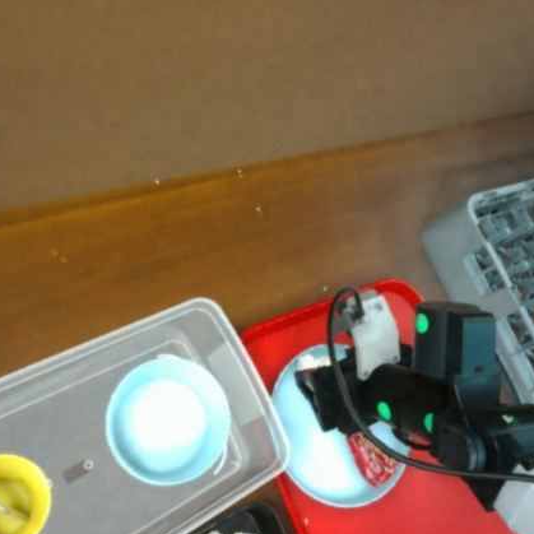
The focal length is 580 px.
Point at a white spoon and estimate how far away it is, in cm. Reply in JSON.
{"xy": [5, 509], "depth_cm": 48.7}
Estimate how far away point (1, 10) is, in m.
0.40
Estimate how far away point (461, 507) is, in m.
0.72
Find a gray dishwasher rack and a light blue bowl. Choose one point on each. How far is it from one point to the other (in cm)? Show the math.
Gray dishwasher rack: at (447, 249), depth ≈ 83.4 cm
Light blue bowl: at (185, 412), depth ≈ 61.3 cm
Offset in the image plane ≈ 38.0 cm
Depth offset = 83.4 - 61.3 = 22.1 cm
Distance = √(offset in the image plane² + depth offset²) = √(38.0² + 22.1²) = 44.0 cm
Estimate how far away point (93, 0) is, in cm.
42.3
